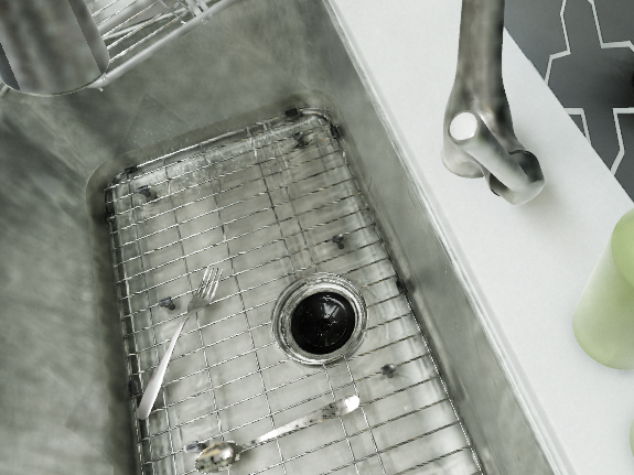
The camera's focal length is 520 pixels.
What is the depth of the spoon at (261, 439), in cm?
56.7
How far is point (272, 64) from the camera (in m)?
0.741
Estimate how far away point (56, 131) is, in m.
0.703
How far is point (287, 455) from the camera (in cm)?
59.6
